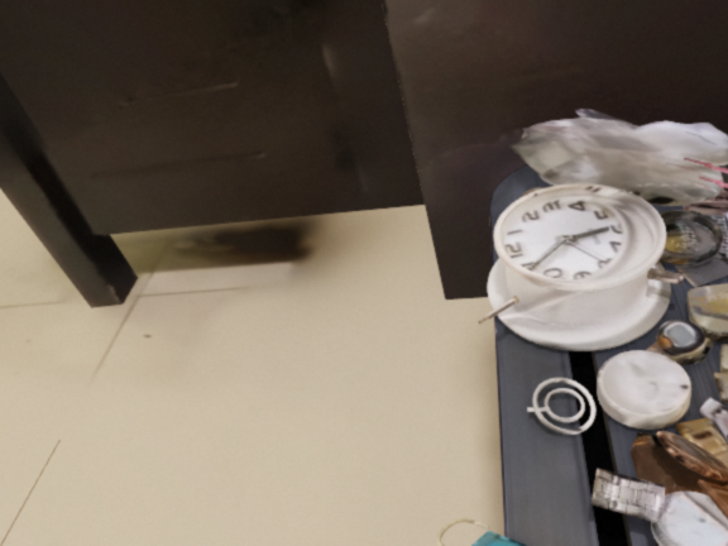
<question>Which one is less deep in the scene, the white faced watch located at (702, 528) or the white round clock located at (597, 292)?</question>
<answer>the white faced watch</answer>
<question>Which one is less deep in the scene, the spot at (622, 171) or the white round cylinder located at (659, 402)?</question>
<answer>the white round cylinder located at (659, 402)</answer>
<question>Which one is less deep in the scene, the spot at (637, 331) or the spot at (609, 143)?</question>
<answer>the spot at (637, 331)</answer>
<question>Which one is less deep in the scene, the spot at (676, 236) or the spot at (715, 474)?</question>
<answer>the spot at (715, 474)</answer>
